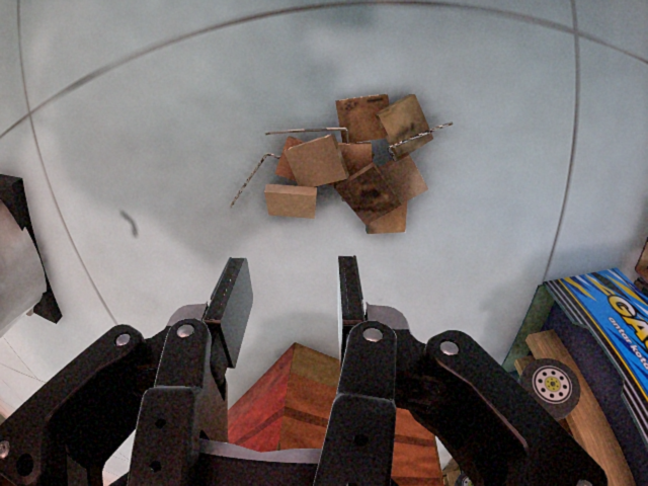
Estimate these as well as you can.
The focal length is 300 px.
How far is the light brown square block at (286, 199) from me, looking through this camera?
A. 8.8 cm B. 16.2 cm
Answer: B
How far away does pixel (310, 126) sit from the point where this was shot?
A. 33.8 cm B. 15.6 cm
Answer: B
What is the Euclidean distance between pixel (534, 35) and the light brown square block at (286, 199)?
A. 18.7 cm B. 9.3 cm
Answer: A
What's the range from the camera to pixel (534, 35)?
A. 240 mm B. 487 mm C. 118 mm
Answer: C
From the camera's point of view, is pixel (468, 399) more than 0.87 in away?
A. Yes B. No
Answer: A
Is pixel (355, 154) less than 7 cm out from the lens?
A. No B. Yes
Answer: A
